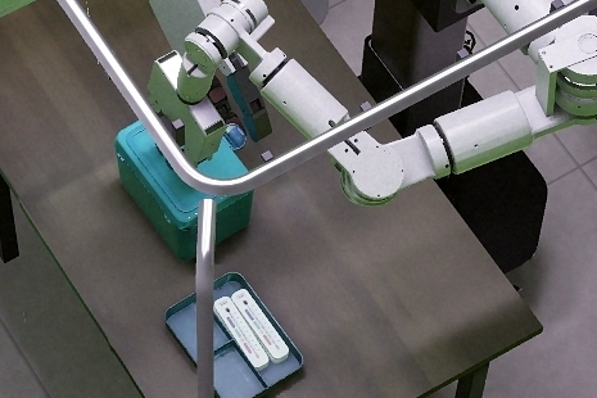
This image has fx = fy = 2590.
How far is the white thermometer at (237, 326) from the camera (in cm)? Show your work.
True size ~ 14.3 cm
Endpoints: (219, 299), (263, 366)
Apparent size = sqrt((263 - 219)**2 + (366 - 299)**2) = 80 px
Distance from the camera = focal length * true size / apparent size = 2590 * 14.3 / 80 = 463.0 cm
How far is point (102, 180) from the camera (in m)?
4.537
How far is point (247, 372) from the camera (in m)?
4.353
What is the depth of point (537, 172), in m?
5.088
